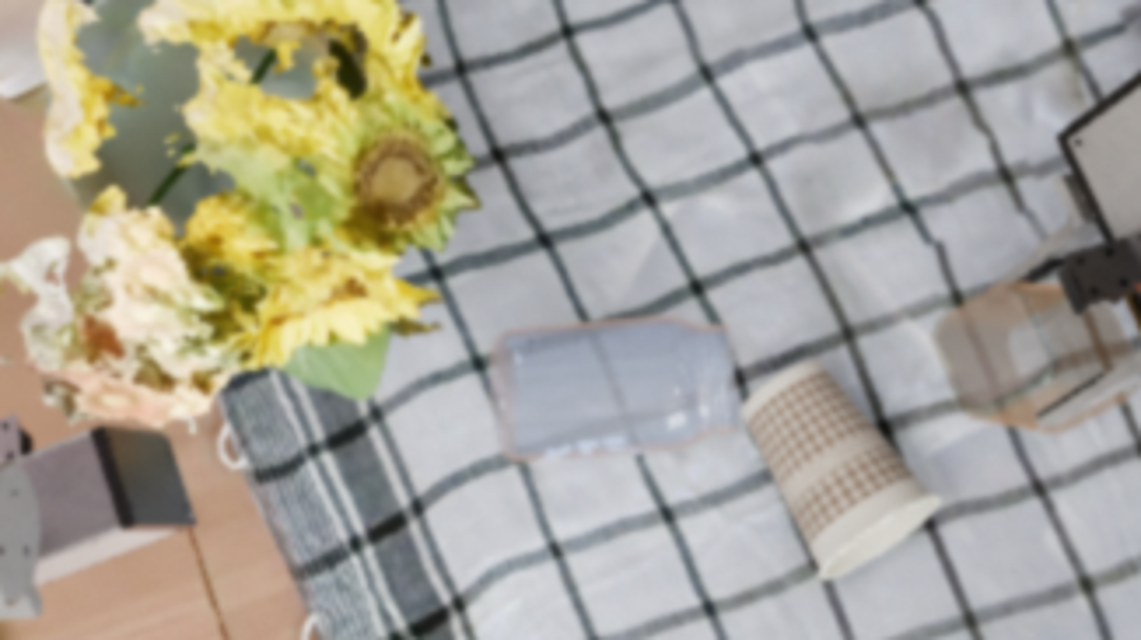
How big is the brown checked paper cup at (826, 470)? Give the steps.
True span ≈ 11.2 cm
Edges: (761, 388), (888, 547)
Apparent span = √((888 - 761)² + (547 - 388)²) = 203 px
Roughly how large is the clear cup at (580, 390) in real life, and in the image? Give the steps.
True span ≈ 12.5 cm
Edges: (490, 398), (734, 377)
Apparent span = √((734 - 490)² + (398 - 377)²) = 245 px
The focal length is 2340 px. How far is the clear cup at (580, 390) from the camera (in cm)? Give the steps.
Depth = focal length × true span / apparent span = 2340 × 12.5 / 245 = 119.4 cm
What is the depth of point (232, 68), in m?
1.036
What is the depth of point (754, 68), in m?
1.280
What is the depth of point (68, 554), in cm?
96.2
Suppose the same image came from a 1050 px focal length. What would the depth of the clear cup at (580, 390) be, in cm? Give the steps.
Depth = focal length × true span / apparent span = 1050 × 12.5 / 245 = 53.6 cm
